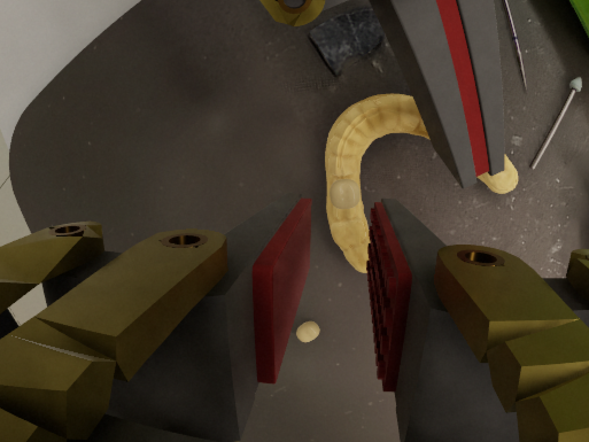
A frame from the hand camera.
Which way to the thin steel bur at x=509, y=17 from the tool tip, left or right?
It's right for the thin steel bur at x=509, y=17.

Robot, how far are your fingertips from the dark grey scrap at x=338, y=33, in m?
0.072 meters in a straight line.

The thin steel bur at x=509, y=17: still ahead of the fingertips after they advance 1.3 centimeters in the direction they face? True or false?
true

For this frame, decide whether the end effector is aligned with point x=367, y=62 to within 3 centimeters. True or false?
false

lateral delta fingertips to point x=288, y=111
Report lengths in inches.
Something like 0.8 inches left.

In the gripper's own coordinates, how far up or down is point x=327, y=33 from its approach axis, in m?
You'd move 0.065 meters up.

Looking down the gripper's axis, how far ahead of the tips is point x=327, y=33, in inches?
Approx. 1.2 inches.

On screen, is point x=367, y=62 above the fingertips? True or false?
True.

